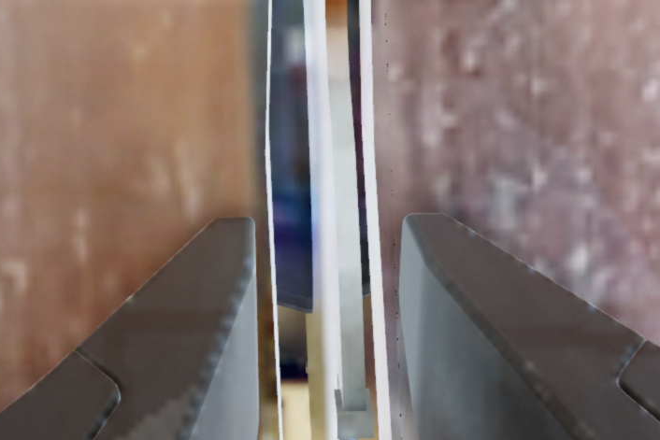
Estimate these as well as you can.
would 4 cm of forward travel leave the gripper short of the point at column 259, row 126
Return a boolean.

False

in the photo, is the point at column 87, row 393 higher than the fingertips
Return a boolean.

False.

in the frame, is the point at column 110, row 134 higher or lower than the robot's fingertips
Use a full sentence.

The point at column 110, row 134 is higher in the frame.

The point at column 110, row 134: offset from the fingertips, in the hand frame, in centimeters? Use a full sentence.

The three-part move needed to put the fingertips on the point at column 110, row 134 is 2.4 cm to the left, 0.6 cm up and 2.0 cm forward.

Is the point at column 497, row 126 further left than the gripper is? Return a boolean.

False

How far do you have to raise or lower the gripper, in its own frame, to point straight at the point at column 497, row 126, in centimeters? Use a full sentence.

In the end effector frame, the vertical misalignment between the approach axis and the point at column 497, row 126 is 0.7 cm up.

